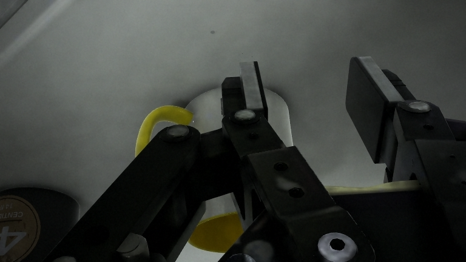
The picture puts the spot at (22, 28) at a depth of 27.9cm.
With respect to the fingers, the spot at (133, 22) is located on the left.
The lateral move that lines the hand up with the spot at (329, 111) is 5.8cm to the right.
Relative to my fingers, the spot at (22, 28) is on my left.
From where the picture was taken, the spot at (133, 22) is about 27.0cm away.
